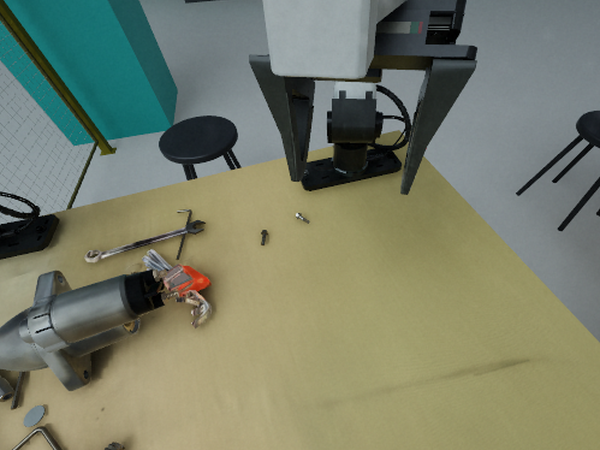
Of the silver combination wrench at pixel (194, 224) and point (281, 132), the one with the larger depth is the silver combination wrench at pixel (194, 224).
From the viewpoint, point (260, 190) is farther than the silver drive end housing at pixel (28, 347) by approximately 0.218 metres.
From the viewpoint, point (435, 217) is farther than point (247, 357) by approximately 0.104 metres.
Point (574, 410) lies at roughly 0.270 metres from the camera.
